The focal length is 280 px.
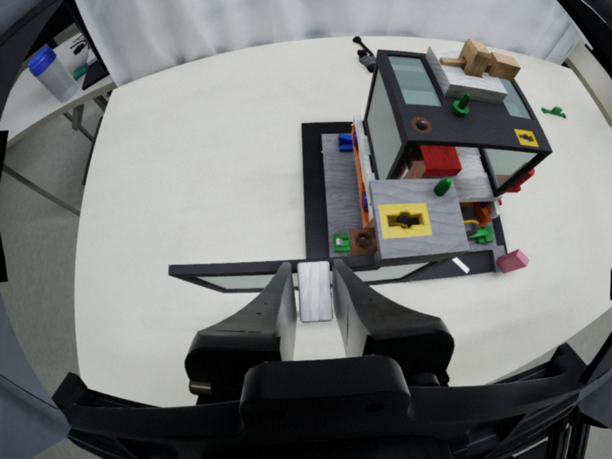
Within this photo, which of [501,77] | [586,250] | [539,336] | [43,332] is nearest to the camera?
[501,77]

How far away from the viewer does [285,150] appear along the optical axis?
402 mm

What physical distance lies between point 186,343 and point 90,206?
1.008 ft

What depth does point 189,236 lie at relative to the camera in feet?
1.196

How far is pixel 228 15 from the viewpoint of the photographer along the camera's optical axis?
40.9cm

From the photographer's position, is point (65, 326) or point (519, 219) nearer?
point (519, 219)

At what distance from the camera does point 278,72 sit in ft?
1.509

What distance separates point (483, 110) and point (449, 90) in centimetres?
3.5

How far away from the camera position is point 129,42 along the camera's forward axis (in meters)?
0.391

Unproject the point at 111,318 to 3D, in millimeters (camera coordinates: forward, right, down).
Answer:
(328, -294, 135)

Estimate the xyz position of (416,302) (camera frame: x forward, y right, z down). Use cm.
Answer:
(32.7, 14.3, 9.4)

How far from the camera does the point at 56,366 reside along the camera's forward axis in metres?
0.949

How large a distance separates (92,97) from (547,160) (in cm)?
108.0

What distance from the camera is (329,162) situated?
376 mm

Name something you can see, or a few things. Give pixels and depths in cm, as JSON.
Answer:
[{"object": "black framed glass panel", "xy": [401, 255], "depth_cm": 11.4}, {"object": "roof", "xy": [501, 115], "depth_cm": 17.6}, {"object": "wooden mallet", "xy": [505, 65], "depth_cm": 15.8}]

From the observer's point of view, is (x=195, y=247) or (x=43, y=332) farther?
(x=43, y=332)

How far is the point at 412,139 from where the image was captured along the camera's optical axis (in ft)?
0.550

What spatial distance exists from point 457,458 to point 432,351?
0.029m
